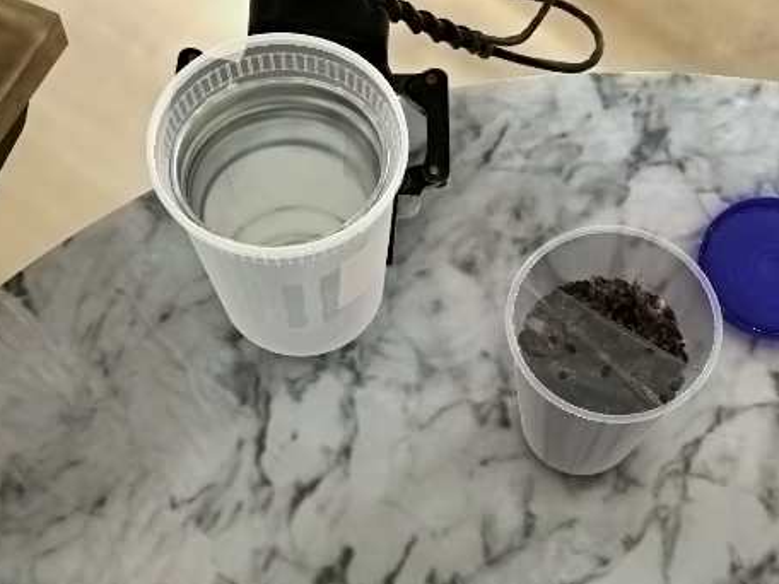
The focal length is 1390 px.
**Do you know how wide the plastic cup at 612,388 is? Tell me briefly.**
Somewhere near 11 centimetres.

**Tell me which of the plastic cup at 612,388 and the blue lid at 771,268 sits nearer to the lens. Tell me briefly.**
It's the plastic cup.

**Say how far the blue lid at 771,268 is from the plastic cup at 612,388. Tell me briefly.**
They're about 20 centimetres apart.

